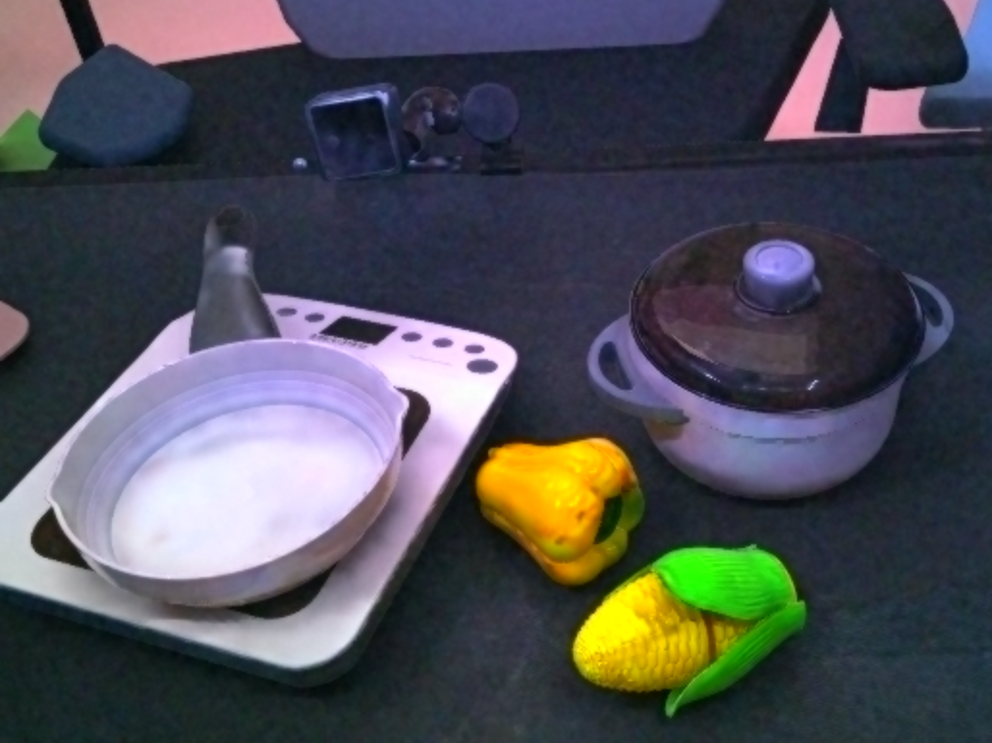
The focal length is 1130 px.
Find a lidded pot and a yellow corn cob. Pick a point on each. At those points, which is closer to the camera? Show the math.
Lidded pot: pixel (801, 309), depth ≈ 42.5 cm
Yellow corn cob: pixel (624, 645), depth ≈ 35.7 cm
Comparison: 35.7 < 42.5
Closer: yellow corn cob
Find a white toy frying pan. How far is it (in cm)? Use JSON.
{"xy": [161, 502], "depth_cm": 40.8}
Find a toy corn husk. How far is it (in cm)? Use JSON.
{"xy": [763, 589], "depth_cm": 37.2}
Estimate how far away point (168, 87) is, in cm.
107.6
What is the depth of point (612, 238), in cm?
58.5
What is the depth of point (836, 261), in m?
0.450
